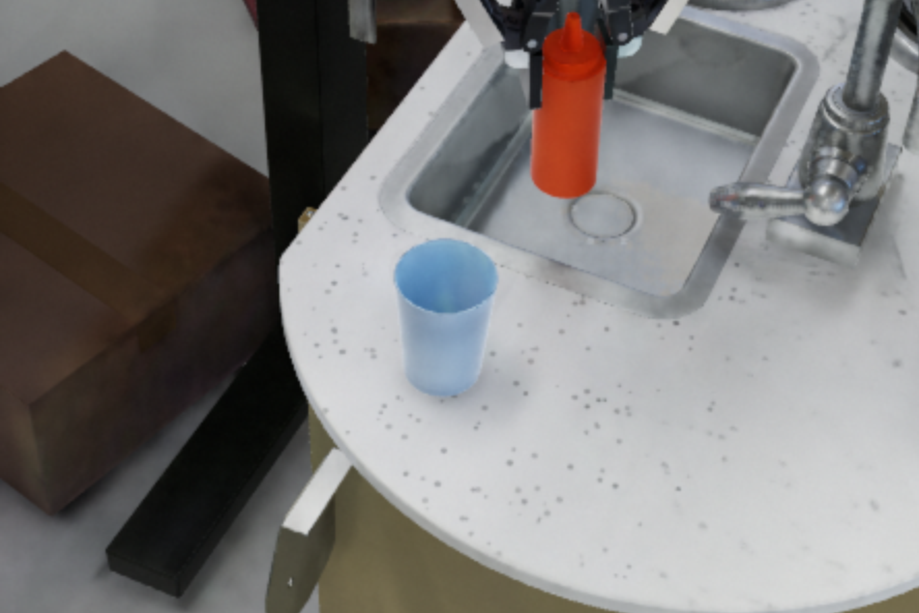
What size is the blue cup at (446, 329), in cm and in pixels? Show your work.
True size ≈ 7.6 cm
Endpoints: (446, 238), (446, 395)
Size in the image = 395 − 238 = 157 px
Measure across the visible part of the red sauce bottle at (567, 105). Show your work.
True size ≈ 3.0 cm
Endpoints: (542, 103), (602, 108)
Size in the image = √((602 − 542)² + (108 − 103)²) = 60 px
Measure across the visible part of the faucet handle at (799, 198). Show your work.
True size ≈ 7.0 cm
Endpoints: (730, 217), (858, 183)
Size in the image = √((858 − 730)² + (217 − 183)²) = 132 px
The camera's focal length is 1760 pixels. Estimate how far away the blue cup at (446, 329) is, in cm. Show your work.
Depth = focal length × true size ÷ size in the image = 1760 × 7.6 ÷ 157 = 85.2 cm
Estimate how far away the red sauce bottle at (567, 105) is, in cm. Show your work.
Depth = focal length × true size ÷ size in the image = 1760 × 3.0 ÷ 60 = 88.0 cm
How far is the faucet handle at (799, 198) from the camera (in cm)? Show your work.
Depth = focal length × true size ÷ size in the image = 1760 × 7.0 ÷ 132 = 93.3 cm
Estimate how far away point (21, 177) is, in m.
1.502
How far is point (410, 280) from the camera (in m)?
0.839
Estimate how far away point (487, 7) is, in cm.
80.7
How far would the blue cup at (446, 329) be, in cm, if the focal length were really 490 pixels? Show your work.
Depth = focal length × true size ÷ size in the image = 490 × 7.6 ÷ 157 = 23.7 cm
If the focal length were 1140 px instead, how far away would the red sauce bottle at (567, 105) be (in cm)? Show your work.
Depth = focal length × true size ÷ size in the image = 1140 × 3.0 ÷ 60 = 57.0 cm
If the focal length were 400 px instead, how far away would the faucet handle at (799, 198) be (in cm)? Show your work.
Depth = focal length × true size ÷ size in the image = 400 × 7.0 ÷ 132 = 21.2 cm
